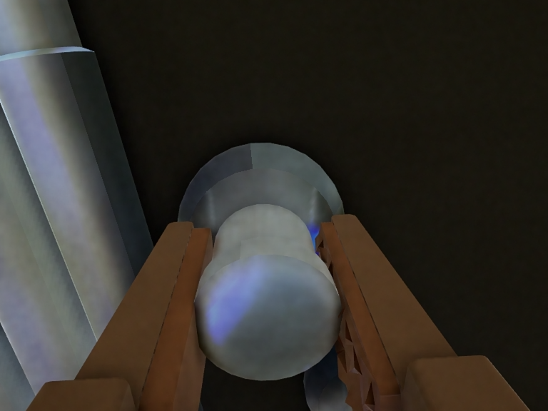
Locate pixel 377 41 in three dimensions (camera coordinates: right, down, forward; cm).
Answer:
(2.1, -3.4, 7.7)

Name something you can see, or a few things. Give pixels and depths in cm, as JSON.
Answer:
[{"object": "white foot cap", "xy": [260, 240], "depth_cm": 4.8}]

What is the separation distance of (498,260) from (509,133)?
3.3cm

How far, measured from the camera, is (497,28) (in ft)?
0.253

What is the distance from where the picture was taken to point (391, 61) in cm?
7.9

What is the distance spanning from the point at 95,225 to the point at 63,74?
2.7cm

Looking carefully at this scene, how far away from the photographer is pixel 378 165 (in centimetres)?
8.6

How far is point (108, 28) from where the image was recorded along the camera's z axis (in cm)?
7.4

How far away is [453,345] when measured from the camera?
0.106 metres

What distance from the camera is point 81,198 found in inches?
2.69

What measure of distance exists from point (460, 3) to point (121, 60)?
6.9 centimetres

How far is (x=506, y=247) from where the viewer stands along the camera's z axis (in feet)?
0.313

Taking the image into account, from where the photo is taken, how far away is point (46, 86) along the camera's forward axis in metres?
0.062

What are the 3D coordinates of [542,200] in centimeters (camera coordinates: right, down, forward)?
(6.5, -0.1, 9.1)

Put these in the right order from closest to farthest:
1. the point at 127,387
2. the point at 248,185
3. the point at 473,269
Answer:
the point at 127,387 → the point at 248,185 → the point at 473,269

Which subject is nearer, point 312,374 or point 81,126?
point 81,126

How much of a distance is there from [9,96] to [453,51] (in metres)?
0.084

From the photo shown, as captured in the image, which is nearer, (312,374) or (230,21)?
(230,21)
